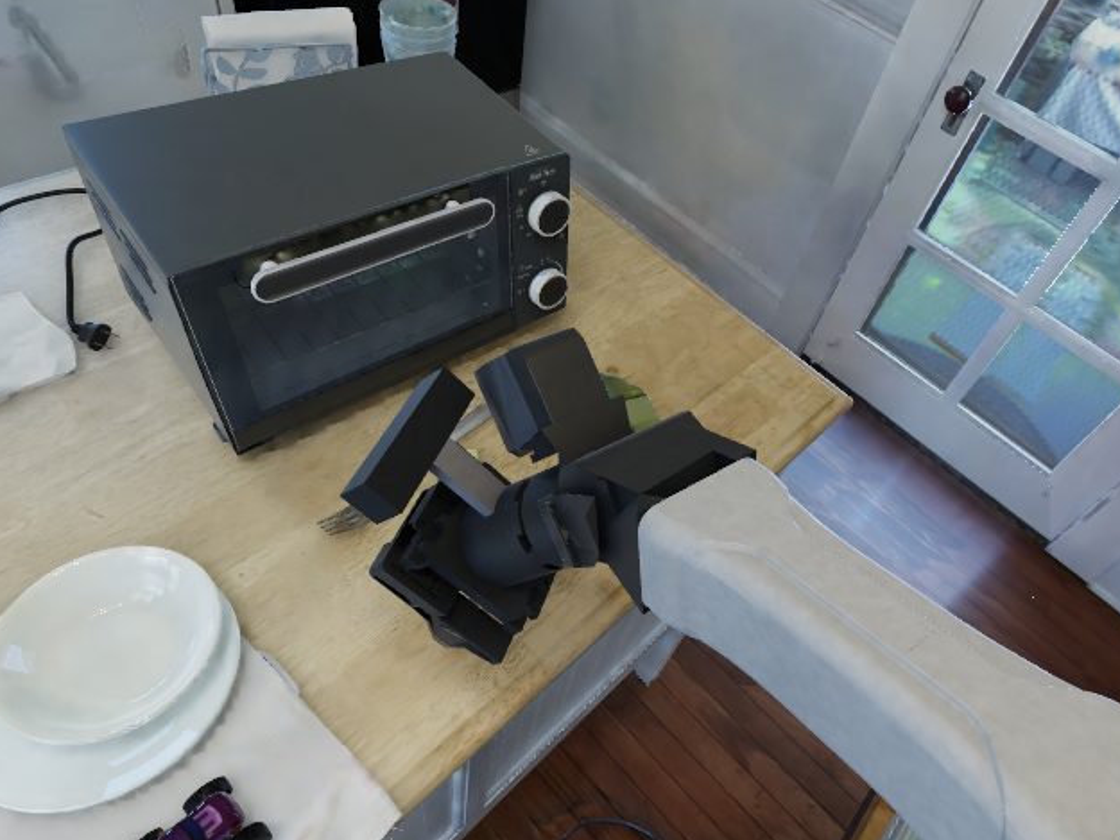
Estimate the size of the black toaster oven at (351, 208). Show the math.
Physical span ≈ 38.3 cm
Opposite edges: (131, 298), (541, 132)
Apparent span = √((541 − 131)² + (298 − 132)²) = 442 px
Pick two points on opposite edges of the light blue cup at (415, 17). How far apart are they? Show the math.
Physical span ≈ 9.6 cm
Opposite edges: (379, 17), (456, 17)
Apparent span = 456 − 379 = 77 px
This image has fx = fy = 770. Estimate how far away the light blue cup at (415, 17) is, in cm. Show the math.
Depth = focal length × physical span / apparent span = 770 × 9.6 / 77 = 96.0 cm
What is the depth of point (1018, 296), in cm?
172.4
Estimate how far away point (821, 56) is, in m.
1.778
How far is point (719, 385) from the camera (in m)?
0.855
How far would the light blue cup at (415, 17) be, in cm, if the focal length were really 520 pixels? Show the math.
Depth = focal length × physical span / apparent span = 520 × 9.6 / 77 = 64.8 cm
